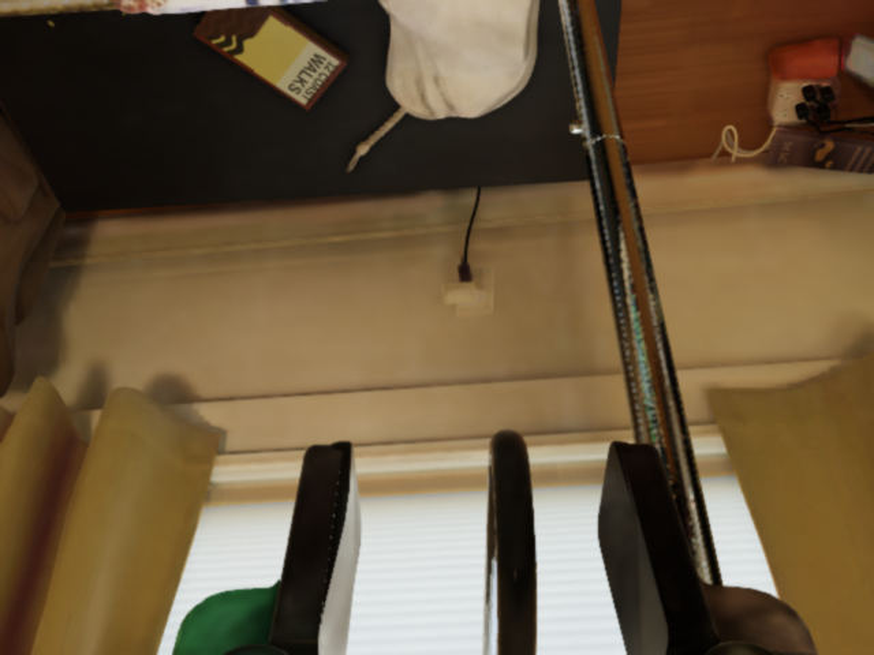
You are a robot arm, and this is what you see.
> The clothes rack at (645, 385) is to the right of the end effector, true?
yep
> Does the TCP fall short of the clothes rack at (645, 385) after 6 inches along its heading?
yep
